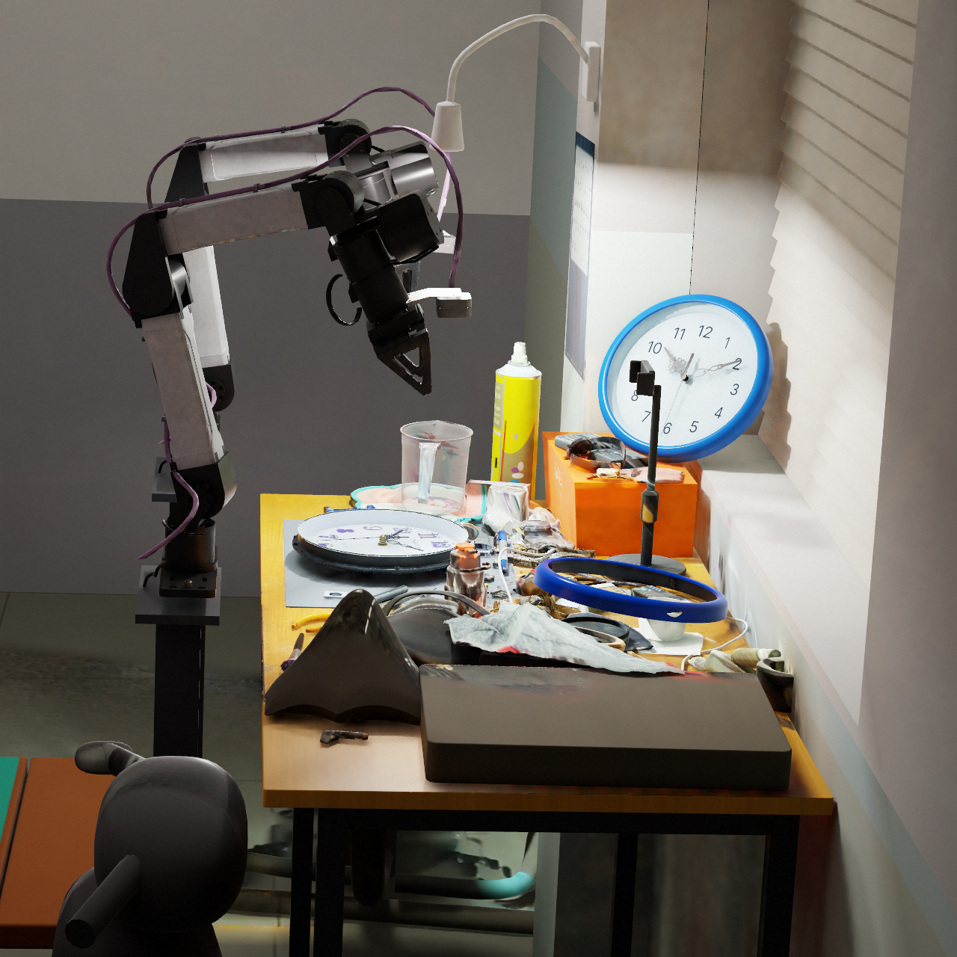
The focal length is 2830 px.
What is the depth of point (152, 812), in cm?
307.9
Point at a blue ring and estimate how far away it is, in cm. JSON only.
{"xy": [703, 591], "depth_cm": 368.5}
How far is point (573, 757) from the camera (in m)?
3.00
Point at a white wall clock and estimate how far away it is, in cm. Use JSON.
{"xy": [402, 536], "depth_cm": 376.3}
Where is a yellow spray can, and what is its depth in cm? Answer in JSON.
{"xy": [511, 468], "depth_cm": 403.9}
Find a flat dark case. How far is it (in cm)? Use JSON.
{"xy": [629, 726], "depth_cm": 306.3}
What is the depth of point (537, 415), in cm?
403.6
